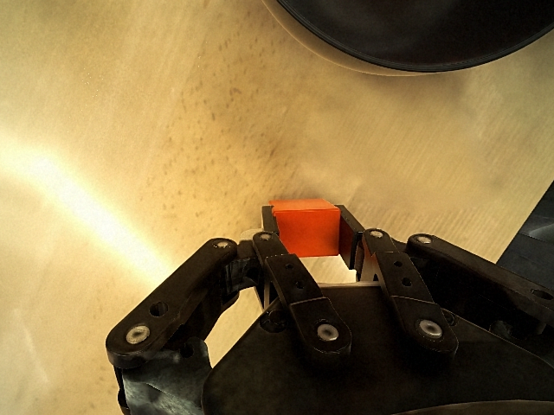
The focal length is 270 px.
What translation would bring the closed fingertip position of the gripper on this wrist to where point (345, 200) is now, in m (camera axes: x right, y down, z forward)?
(0.032, -0.013, 0.017)

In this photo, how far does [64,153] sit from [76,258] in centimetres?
6.9

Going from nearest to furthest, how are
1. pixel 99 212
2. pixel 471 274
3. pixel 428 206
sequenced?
pixel 471 274 < pixel 99 212 < pixel 428 206

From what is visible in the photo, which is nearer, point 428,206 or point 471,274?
point 471,274

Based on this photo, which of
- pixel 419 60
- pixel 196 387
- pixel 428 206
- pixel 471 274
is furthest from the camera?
pixel 428 206

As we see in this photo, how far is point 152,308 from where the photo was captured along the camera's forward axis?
0.076m

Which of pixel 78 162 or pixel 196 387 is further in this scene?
pixel 78 162

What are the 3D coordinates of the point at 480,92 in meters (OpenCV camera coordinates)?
(0.131, -0.074, 0.178)

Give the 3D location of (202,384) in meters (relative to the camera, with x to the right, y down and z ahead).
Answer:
(-0.019, 0.043, 0.065)

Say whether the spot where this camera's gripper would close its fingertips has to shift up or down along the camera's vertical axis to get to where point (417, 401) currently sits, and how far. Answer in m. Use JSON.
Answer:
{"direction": "down", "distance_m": 0.033}

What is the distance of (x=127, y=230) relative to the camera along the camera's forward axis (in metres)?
0.171

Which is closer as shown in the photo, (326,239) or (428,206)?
(326,239)

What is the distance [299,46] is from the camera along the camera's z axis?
0.160m

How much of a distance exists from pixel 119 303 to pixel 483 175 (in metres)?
0.267

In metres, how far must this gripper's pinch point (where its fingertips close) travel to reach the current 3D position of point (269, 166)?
0.040

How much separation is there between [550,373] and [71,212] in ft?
0.728

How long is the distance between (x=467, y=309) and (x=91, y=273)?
0.208 meters

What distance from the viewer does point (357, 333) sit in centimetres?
7.3

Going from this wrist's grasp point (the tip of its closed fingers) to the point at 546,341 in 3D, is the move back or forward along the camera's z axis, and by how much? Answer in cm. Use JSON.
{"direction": "back", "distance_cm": 8.5}

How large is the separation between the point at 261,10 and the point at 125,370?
182 millimetres

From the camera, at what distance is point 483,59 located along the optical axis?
108 mm

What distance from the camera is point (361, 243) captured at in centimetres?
12.5

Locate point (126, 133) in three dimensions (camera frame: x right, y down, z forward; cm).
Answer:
(-9.2, -4.5, 15.9)

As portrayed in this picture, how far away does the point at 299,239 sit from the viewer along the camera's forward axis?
146 mm

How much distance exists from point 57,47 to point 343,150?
179 mm

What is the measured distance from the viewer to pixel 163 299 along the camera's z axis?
0.078 meters

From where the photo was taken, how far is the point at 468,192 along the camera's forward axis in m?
0.191
